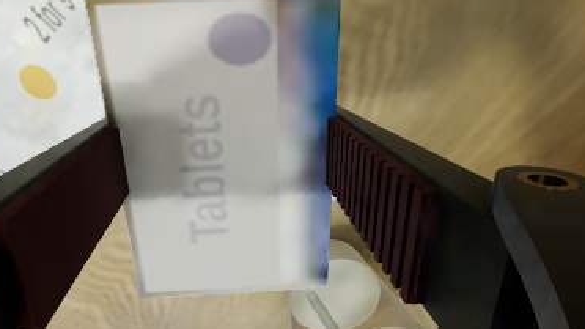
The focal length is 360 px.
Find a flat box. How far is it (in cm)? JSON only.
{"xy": [203, 115], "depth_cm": 10.6}
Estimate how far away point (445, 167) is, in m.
0.063
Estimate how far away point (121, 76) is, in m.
0.101
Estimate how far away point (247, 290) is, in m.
0.129
